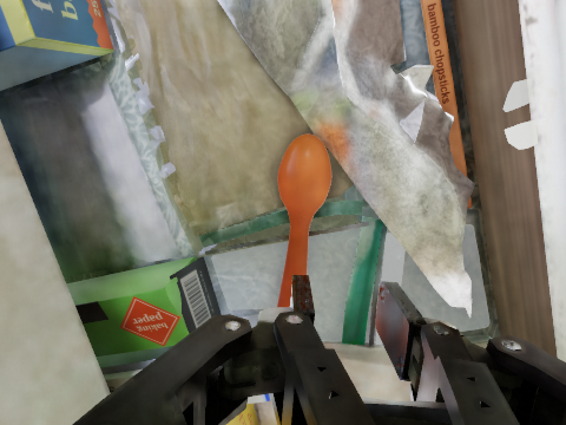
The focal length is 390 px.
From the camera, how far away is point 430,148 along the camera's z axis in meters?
0.21

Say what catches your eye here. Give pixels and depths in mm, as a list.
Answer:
- orange spoon (298, 187): 240 mm
- crumpled silver foil (395, 141): 211 mm

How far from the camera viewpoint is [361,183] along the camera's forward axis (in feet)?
0.79

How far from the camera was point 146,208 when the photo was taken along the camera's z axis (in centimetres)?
27.5

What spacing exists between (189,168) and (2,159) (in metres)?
0.11

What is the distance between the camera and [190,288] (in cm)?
25.4

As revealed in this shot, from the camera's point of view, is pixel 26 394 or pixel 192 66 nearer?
pixel 26 394

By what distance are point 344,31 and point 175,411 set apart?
192 millimetres

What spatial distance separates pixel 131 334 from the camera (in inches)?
9.73

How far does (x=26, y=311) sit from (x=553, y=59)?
0.23 m

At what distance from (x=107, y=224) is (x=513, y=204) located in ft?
0.84

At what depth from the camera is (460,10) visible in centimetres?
21.1

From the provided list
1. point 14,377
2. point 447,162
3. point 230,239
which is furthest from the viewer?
point 230,239

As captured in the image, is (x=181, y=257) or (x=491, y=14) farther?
(x=181, y=257)

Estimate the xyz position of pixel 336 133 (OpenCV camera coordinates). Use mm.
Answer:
(31, -45, 227)

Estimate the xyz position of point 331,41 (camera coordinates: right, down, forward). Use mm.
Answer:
(24, -85, 197)

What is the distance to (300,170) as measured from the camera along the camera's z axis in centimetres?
23.7

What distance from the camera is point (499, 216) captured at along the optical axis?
21.6 cm
